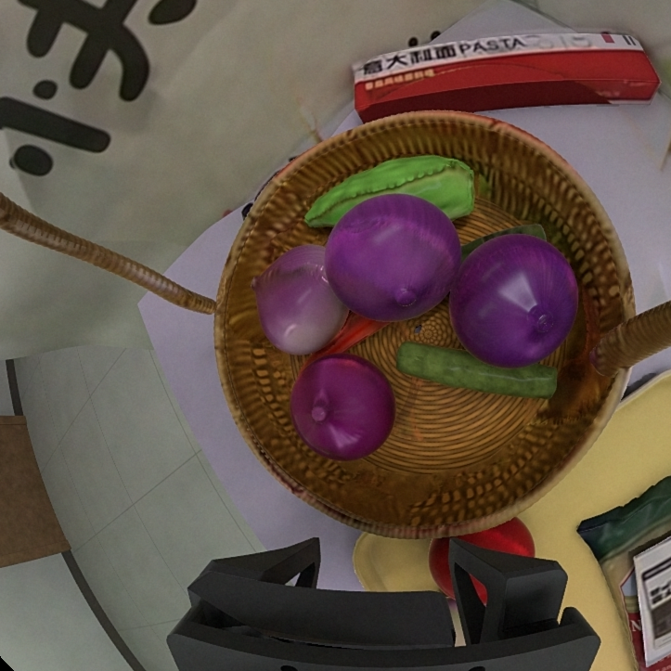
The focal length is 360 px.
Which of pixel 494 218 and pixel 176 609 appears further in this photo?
pixel 176 609

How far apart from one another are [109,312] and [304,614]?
41.2cm

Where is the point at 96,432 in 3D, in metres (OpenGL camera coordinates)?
(-1.271, -0.537, -1.606)

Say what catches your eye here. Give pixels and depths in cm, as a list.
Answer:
- purple onion [500, 287]: 17.4 cm
- pasta box [534, 69]: 20.9 cm
- cucumber [434, 369]: 23.0 cm

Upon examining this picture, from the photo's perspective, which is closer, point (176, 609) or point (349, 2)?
point (349, 2)

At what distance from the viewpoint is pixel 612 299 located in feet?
0.521

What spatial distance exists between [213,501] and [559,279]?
1.411m

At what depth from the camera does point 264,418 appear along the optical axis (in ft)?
0.823

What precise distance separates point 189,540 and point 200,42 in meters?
1.642

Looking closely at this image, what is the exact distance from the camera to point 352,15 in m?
0.222

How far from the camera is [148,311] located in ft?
1.296

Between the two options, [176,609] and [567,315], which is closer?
[567,315]

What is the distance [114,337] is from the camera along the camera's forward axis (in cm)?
43.0

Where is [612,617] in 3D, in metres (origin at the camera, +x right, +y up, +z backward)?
(0.219, -0.256, -0.180)

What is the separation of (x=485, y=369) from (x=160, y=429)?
58.72 inches

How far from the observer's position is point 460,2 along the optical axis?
9.76 inches

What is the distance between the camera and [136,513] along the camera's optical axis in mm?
1453

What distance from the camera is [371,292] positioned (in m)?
0.188
